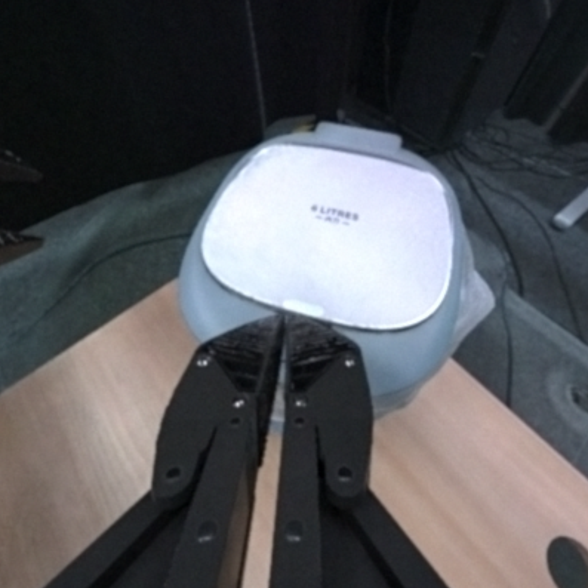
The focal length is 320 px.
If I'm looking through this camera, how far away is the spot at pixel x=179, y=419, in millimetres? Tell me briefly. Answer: 88 millimetres from the camera.
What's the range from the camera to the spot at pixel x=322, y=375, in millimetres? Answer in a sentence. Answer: That's 103 millimetres.
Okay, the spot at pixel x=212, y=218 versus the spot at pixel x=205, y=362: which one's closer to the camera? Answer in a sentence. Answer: The spot at pixel x=205, y=362 is closer.
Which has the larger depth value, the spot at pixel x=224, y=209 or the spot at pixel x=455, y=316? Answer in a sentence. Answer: The spot at pixel x=224, y=209 is the farther one.
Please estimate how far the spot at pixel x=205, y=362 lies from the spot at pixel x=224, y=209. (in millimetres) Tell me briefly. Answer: Best guess: 144 millimetres.
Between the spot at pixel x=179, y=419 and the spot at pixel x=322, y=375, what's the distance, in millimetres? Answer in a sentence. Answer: I'd say 41 millimetres.
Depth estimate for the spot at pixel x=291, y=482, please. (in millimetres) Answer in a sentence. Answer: The depth is 71 millimetres.
